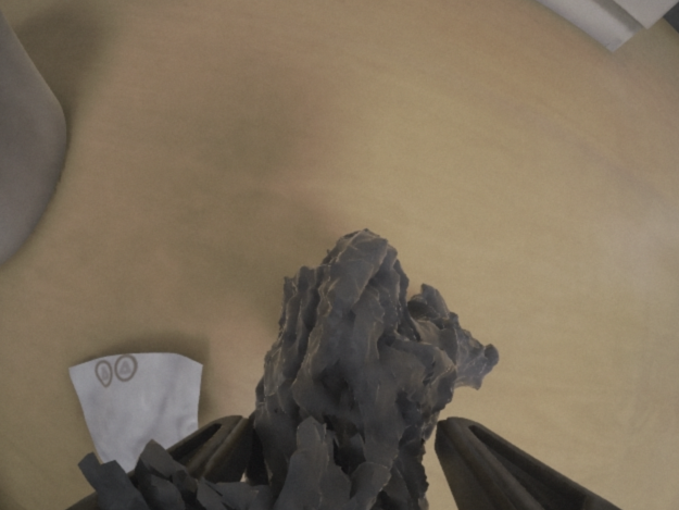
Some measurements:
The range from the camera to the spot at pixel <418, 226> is 0.253 meters.
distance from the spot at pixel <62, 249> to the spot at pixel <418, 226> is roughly 0.267 meters
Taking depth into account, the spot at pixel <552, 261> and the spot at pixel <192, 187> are 0.295 meters apart.
